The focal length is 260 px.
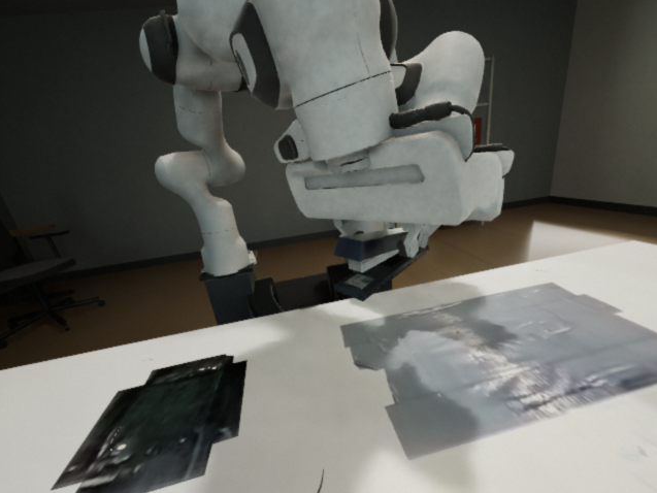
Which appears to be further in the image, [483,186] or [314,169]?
[483,186]

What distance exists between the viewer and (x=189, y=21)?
38.0 cm

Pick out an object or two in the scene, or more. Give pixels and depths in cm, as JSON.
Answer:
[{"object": "black stapler", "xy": [370, 256], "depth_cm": 26.7}]

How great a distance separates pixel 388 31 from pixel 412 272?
2063 millimetres

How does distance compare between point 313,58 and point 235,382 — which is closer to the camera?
point 313,58

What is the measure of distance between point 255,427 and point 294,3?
339 mm

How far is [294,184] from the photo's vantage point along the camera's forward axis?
0.995 ft

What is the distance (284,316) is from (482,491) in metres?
0.303

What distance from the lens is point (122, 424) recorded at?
260mm

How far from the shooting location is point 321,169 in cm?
26.2

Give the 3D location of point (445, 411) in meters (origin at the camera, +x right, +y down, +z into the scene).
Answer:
(0.105, 0.149, 0.231)

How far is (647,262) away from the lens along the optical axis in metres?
0.432

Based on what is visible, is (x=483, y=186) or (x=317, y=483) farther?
(x=483, y=186)

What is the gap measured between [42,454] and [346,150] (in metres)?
0.394

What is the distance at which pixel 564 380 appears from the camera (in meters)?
0.246

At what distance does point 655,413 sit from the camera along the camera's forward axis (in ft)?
0.683

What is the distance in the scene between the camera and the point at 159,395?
29.0cm

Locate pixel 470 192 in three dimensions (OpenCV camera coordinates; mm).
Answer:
(110, -42, 198)
